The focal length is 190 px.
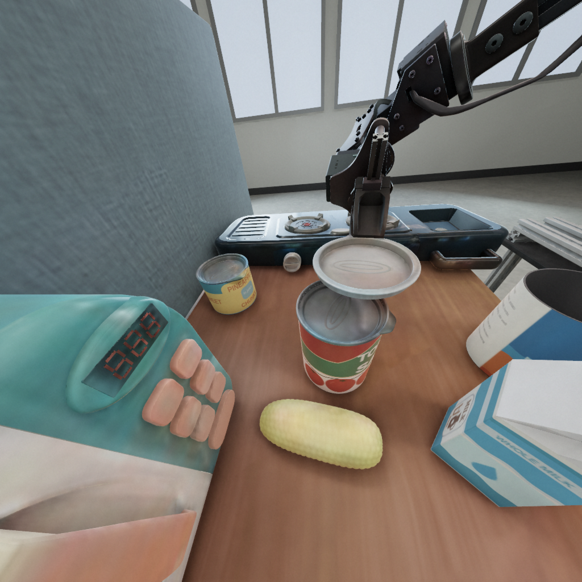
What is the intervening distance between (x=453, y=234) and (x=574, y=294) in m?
0.144

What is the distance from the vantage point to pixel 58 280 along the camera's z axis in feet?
0.461

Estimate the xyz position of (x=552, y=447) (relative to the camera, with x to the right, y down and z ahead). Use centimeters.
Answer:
(10.4, 6.2, 7.6)

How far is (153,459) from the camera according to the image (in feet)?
0.282

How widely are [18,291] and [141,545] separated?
0.160 metres

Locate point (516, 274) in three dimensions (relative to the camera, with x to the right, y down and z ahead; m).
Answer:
(1.386, -0.100, 1.183)

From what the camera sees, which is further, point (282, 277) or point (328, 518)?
point (282, 277)

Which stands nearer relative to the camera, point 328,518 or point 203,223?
point 328,518

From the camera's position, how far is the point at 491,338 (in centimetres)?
15.9

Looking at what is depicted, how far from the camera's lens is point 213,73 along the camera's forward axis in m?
0.350

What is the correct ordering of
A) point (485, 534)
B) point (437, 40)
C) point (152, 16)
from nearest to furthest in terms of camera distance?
1. point (485, 534)
2. point (437, 40)
3. point (152, 16)

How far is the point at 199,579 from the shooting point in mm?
107

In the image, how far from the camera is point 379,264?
0.128 metres

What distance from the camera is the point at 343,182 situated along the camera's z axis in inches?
6.80

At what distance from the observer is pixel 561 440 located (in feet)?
0.243

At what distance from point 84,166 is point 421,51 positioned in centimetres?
29.0

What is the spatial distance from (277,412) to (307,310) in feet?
0.252
